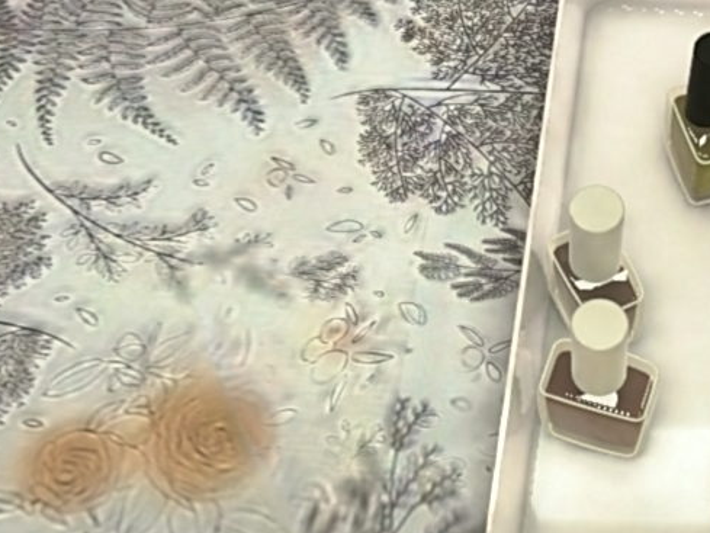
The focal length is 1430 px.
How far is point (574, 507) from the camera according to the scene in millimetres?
411

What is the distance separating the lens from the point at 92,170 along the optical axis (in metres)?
0.490

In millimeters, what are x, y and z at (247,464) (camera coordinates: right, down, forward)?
(-32, 59, 434)

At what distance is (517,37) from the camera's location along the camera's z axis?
0.494 metres

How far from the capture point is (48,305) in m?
0.468

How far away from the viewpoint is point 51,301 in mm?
469

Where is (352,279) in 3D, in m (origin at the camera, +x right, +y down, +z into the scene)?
(-0.001, 0.004, 0.458)

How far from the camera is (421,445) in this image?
42.9 centimetres

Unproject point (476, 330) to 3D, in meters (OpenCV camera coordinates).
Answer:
(0.038, 0.020, 0.444)

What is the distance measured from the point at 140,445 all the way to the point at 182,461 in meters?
0.014

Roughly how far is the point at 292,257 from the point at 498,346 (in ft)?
0.243

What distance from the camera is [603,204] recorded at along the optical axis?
38.0 cm

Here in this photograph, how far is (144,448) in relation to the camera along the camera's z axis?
1.445 ft

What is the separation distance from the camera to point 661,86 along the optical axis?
0.474 m
